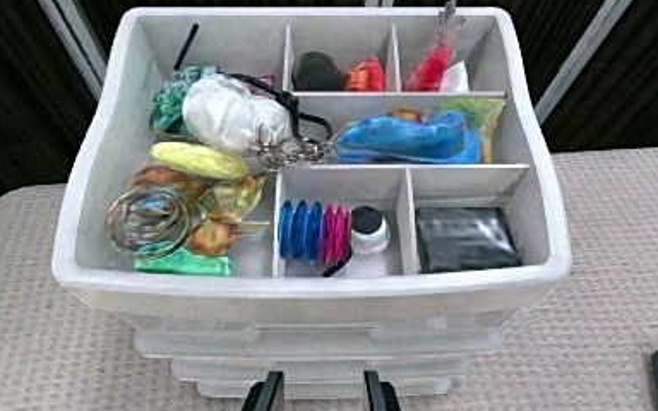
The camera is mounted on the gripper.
Prompt: Please report the distance between the lens and the point at (233, 33). Answer in cm. Number only.
Response: 22.4

Prompt: Please report the distance between the lens and the black hair tie at (292, 103). Answer in cm. Number only.
Response: 19.1

Prompt: Check whether the point at (187, 382) lies at a greater depth than the red packet at (420, 76). Write 1 for yes and 0 for no.
Response: 1

